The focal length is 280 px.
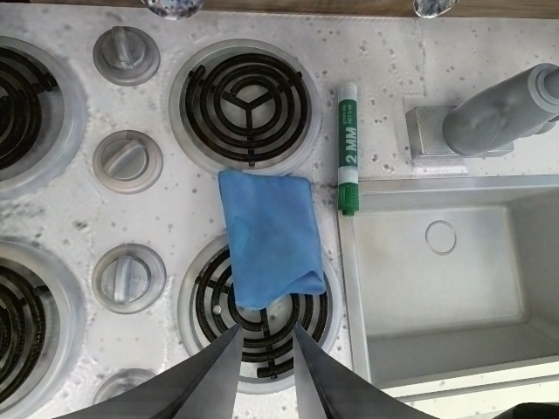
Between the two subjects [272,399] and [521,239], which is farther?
[521,239]

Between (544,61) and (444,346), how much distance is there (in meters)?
0.323

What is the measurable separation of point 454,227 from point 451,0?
23.2 centimetres

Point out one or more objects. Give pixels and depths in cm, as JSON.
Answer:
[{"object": "green marker", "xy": [348, 161], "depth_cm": 24.1}, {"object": "stove knob", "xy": [127, 167], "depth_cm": 22.5}, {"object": "blue cloth", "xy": [271, 206], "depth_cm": 22.8}]

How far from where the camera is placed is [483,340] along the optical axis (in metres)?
0.302

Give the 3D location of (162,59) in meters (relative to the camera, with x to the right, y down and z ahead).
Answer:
(-0.104, -0.133, 0.252)

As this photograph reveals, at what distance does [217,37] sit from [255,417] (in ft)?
1.071

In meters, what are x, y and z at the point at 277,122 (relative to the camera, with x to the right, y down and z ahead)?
(-0.002, -0.074, 0.240)

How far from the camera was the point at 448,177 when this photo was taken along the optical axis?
27.2 cm

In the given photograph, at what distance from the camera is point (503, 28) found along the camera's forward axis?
30.5cm

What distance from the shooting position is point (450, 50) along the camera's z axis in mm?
292

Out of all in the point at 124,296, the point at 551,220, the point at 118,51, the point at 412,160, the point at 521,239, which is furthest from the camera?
the point at 521,239

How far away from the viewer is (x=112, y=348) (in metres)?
0.216

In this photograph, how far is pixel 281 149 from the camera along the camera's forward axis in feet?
0.771

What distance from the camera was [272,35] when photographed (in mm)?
269

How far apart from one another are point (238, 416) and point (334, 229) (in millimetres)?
168

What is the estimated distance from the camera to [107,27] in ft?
0.818

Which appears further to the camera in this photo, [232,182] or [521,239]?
[521,239]
